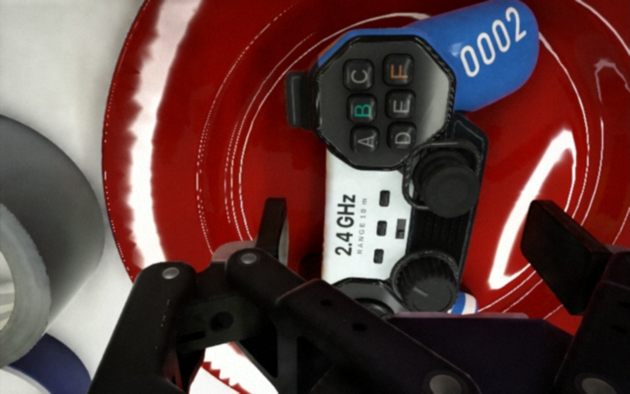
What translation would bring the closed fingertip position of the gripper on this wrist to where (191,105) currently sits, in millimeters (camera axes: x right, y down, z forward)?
(-81, -39, 1)

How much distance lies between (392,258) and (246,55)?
96 millimetres

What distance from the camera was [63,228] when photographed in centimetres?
17.5

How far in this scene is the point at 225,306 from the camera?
0.349 feet

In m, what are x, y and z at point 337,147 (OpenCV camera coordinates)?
(0.008, -0.017, 0.150)

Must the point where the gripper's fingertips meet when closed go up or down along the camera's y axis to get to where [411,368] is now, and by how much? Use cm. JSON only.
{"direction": "down", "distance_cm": 2.5}

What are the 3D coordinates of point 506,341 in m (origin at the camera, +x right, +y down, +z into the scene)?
(0.039, 0.029, 0.087)

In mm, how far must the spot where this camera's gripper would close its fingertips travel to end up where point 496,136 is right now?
57

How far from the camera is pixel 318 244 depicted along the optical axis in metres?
0.208

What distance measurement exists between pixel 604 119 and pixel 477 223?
0.068m

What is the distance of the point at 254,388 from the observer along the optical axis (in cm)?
22.0

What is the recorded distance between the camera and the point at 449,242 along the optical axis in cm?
16.7

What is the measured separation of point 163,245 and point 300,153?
73 millimetres

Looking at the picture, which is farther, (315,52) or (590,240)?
(315,52)

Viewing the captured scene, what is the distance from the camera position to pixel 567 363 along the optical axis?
0.074 metres

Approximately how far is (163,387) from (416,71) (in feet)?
0.368

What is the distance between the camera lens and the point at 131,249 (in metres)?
0.186

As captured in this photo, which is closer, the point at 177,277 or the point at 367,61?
the point at 177,277

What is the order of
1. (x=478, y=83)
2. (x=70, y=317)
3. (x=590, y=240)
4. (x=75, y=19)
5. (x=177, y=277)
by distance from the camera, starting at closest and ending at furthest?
(x=177, y=277)
(x=590, y=240)
(x=478, y=83)
(x=75, y=19)
(x=70, y=317)

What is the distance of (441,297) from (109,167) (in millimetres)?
137

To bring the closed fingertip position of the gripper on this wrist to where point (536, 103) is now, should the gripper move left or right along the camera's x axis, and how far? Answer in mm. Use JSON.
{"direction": "right", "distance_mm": 60}

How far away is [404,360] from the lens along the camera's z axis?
0.074 metres

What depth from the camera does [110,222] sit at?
0.180 m

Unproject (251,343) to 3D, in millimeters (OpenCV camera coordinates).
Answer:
(-17, 38, 114)

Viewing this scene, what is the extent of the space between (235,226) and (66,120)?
0.282 feet

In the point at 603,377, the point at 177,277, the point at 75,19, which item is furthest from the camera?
the point at 75,19

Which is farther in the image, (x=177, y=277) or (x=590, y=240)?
(x=590, y=240)
